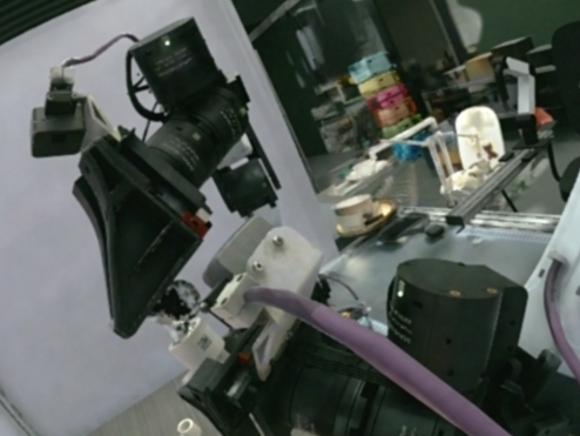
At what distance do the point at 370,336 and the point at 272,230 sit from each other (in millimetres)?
122

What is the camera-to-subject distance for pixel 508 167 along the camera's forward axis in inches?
43.74

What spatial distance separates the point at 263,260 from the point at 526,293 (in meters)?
0.136

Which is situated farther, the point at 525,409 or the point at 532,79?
the point at 532,79

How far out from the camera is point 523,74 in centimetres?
113.6

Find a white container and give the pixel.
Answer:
(348,215)

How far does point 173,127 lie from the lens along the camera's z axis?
292mm

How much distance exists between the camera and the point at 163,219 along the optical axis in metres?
0.258

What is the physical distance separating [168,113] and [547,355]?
355 mm

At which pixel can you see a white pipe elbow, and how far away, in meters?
(184, 430), 0.670 meters

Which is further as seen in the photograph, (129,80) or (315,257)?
(129,80)

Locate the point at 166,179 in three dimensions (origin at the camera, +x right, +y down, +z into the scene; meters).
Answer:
(-0.082, -0.026, 0.258)

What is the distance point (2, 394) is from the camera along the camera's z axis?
781 millimetres

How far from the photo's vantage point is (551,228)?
78.2cm

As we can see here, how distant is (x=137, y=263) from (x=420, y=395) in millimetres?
210

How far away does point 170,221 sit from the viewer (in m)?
0.256

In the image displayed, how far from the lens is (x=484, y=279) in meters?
0.185

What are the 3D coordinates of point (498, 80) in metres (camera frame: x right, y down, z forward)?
(0.637, -0.425, 1.073)
